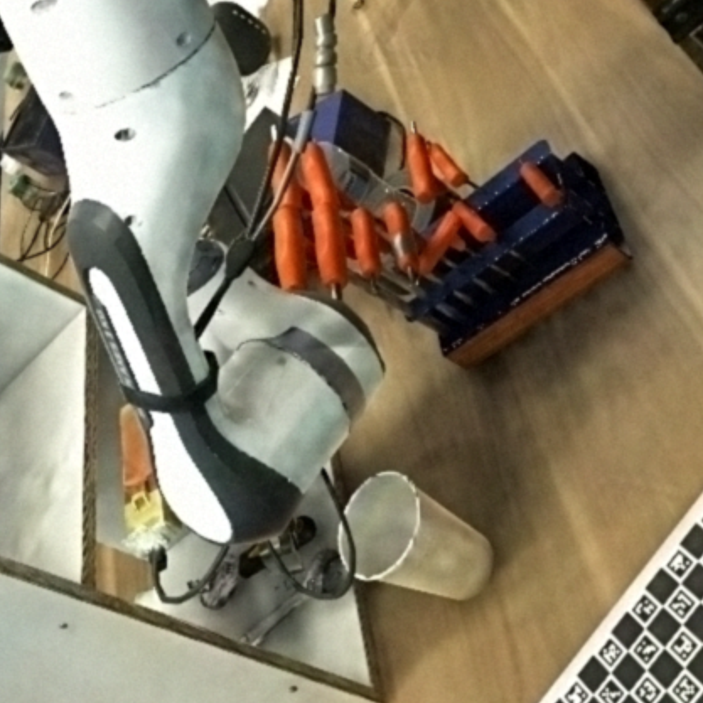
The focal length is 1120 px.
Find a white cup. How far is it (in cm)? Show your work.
Pixel: (388, 540)
Endpoints: (408, 588), (427, 495)
Apparent size = √((427 - 408)² + (588 - 495)²) = 95 px
True size ≈ 7.5 cm
Depth = focal length × true size / apparent size = 1120 × 7.5 / 95 = 88.4 cm
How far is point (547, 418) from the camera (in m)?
0.957
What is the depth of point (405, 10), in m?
1.440
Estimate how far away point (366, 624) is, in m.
1.002
